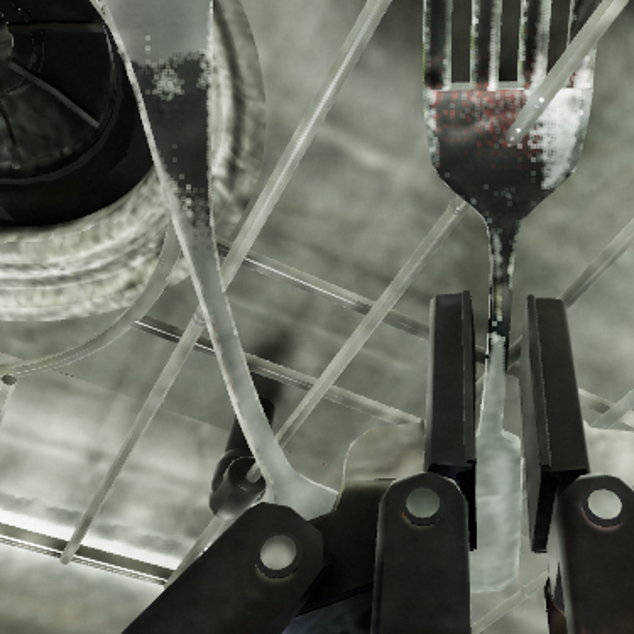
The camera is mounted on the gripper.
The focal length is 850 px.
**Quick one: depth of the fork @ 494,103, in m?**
0.119 metres

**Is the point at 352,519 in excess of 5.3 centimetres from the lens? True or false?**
true

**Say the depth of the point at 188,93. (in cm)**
11.9 centimetres

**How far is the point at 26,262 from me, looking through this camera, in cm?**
19.8 centimetres

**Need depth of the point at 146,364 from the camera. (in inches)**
8.4 inches

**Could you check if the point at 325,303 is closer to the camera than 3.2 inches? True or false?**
false

